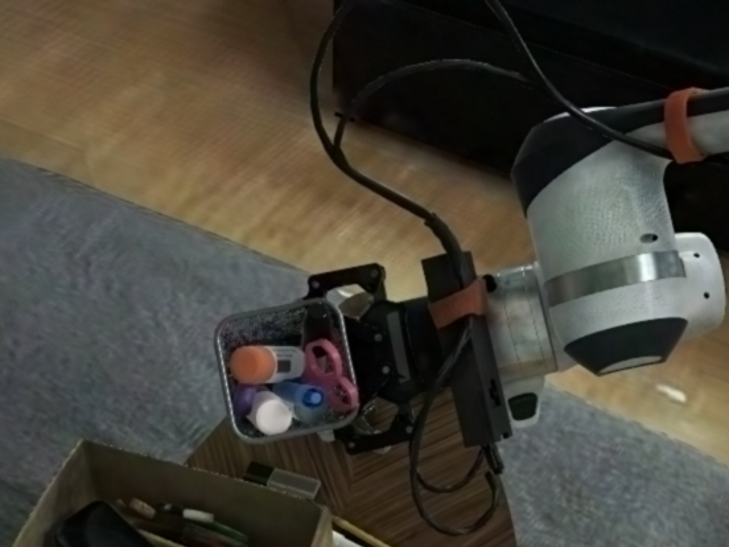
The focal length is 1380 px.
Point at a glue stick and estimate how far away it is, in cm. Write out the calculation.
Position in the image: (276, 420)
Endpoints: (257, 428), (280, 397)
Apparent size = √((280 - 257)² + (428 - 397)²) = 39 px
Real size ≈ 2.8 cm
Distance = focal length × real size / apparent size = 1380 × 2.8 / 39 = 99.1 cm
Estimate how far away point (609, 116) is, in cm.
92.5
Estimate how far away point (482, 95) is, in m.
2.796
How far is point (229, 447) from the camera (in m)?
1.298
